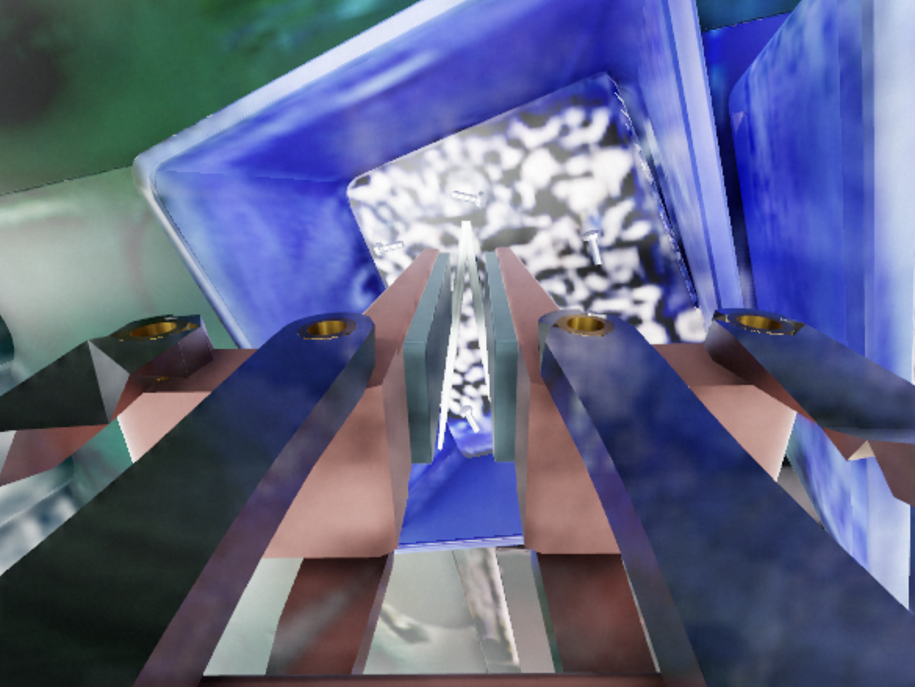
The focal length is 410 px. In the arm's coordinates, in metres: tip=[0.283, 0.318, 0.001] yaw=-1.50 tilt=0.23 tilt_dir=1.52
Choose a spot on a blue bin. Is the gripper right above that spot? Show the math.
Blue bin: at (210, 187)
Spot straight below the gripper: (487, 267)
Gap right in the image ≈ -0.067 m
Gap up in the image ≈ 0.027 m
Image right, in the arm's axes = (cos(yaw), sin(yaw)) = (cos(-1.50), sin(-1.50)) = (0.071, -0.997)
Image up, in the arm's axes = (-sin(yaw), cos(yaw)) = (0.997, 0.071)
Move = gap right × image right + gap up × image up = -0.067 × (0.071, -0.997) + 0.027 × (0.997, 0.071) = (0.022, 0.069) m
Target = tip + move = (0.283, 0.318) + (0.022, 0.069) = (0.305, 0.387) m
Length of the move = √(0.022² + 0.069²) = 0.072 m
Lined up (within 0.02 m)? 0.072 ≥ 0.02, so no
